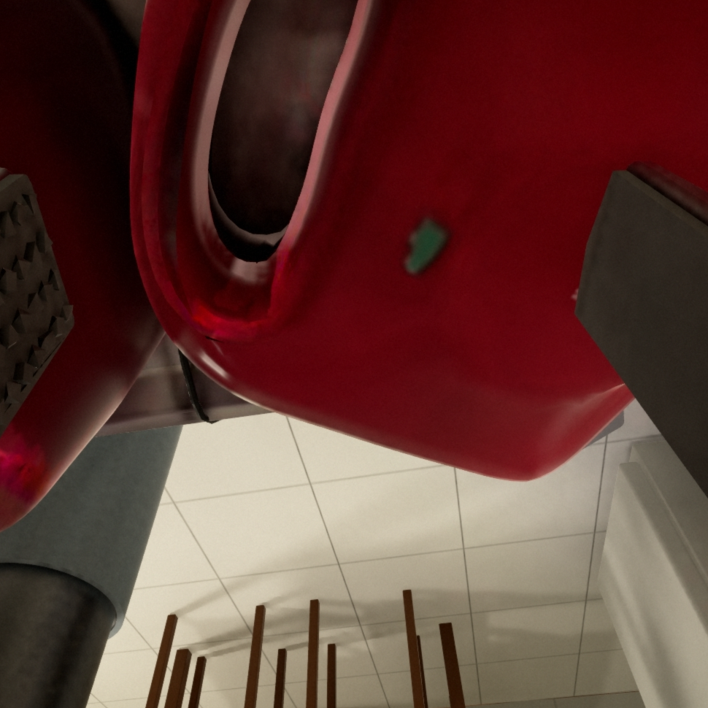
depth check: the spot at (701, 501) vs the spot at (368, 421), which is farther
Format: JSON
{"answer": "spot at (701, 501)"}
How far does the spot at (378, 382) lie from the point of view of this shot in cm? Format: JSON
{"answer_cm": 19.7}
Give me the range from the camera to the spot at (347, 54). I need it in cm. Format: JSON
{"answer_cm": 16.5}
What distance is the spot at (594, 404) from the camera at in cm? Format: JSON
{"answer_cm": 20.5}
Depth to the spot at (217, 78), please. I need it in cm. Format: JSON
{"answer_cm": 16.6}
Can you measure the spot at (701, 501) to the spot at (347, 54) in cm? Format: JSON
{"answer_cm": 161.4}
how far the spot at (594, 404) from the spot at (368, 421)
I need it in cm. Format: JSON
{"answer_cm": 8.2}
